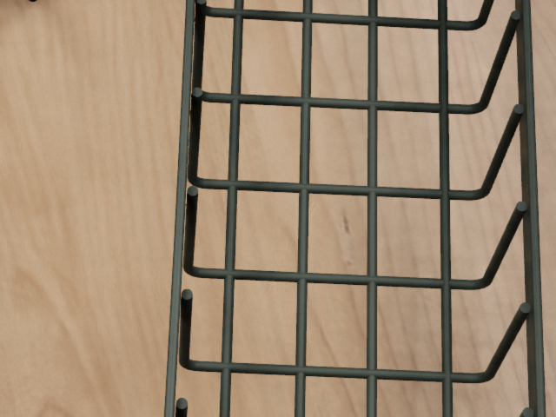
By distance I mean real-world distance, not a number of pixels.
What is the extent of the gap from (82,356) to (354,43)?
15.6 cm

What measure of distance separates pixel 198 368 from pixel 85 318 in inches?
6.20

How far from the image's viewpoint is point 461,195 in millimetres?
549

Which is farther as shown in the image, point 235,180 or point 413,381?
point 413,381

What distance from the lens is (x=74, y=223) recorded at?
69.0 cm

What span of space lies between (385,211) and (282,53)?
0.072 m

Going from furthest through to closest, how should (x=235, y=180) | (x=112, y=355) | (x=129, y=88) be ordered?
(x=129, y=88) → (x=112, y=355) → (x=235, y=180)

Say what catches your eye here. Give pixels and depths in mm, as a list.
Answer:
- dark grey wire basket [529,160]: 492 mm

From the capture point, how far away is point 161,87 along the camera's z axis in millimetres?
715

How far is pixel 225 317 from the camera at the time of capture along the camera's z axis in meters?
0.530

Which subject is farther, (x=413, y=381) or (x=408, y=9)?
(x=408, y=9)

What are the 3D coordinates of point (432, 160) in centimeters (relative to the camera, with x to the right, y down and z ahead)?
(5.5, -1.7, 70.9)

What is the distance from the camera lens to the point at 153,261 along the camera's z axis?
68.5 cm

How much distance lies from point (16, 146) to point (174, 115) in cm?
5.7

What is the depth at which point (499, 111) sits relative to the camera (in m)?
0.719

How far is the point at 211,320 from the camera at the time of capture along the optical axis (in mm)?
677

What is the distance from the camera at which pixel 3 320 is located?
67.3 centimetres

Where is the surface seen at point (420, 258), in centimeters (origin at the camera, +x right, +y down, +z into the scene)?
(5.0, 1.7, 69.2)
